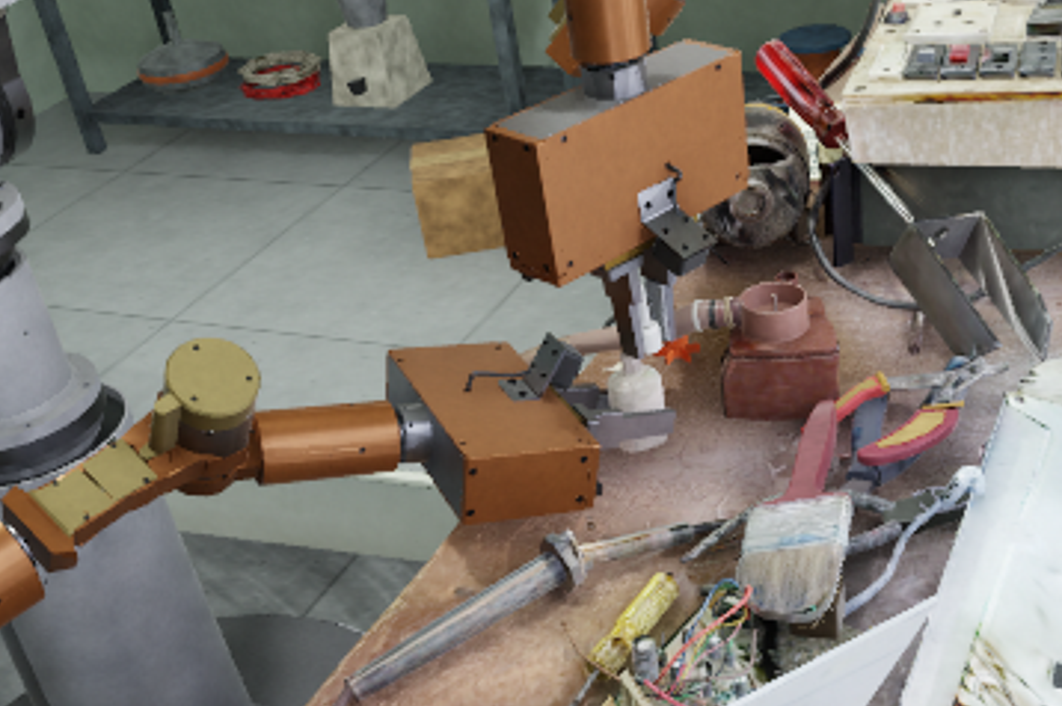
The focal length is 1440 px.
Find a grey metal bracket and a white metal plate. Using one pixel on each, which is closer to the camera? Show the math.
Grey metal bracket: at (921, 262), depth ≈ 97.3 cm
White metal plate: at (1027, 591), depth ≈ 74.5 cm
Comparison: 74.5 < 97.3
Closer to the camera: white metal plate
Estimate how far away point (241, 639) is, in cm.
157.5
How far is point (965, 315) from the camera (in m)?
0.95
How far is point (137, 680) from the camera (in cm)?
120.2
